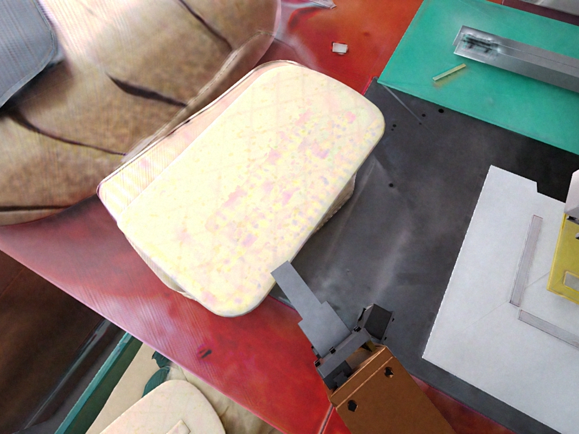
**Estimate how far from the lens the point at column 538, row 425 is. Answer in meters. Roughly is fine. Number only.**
0.30

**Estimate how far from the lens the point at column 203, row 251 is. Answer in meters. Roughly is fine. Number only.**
0.26

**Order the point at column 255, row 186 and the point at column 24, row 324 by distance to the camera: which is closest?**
point at column 255, row 186

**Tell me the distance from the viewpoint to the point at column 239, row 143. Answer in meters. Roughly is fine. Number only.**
0.31

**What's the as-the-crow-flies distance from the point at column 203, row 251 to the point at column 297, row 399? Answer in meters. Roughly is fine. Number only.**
0.21

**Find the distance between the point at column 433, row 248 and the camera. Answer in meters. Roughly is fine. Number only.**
0.38

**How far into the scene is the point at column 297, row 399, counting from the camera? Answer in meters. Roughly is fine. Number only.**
0.33

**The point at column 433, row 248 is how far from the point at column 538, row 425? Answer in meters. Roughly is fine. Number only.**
0.22

